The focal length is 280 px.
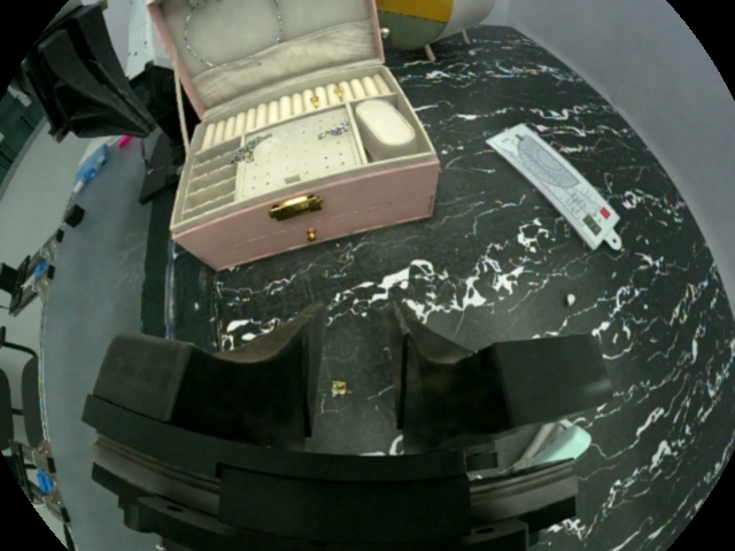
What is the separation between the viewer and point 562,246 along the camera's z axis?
9.39 inches

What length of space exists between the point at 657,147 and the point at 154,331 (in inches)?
32.77

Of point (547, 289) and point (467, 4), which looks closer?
point (547, 289)

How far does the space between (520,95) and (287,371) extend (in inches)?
18.82

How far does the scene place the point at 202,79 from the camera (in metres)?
0.231

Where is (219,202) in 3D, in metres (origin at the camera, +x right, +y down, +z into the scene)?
(-0.124, -0.062, 0.208)

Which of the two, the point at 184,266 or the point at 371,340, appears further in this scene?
the point at 184,266

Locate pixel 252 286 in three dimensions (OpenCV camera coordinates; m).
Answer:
(-0.114, 0.011, 0.260)

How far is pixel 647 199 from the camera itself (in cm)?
24.5

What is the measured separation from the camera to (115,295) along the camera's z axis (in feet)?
0.929

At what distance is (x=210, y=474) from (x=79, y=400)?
0.497 metres

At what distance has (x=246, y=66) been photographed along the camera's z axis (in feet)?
0.765

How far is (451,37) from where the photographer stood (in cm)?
42.2

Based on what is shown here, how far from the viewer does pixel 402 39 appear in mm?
345

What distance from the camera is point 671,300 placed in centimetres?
19.5

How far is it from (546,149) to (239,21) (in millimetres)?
394

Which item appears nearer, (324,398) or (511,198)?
(324,398)

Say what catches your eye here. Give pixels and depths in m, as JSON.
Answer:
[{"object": "pink jewelry box", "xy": [264, 98], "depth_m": 0.257}, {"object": "blue rectangular block", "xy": [95, 167], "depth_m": 0.413}]
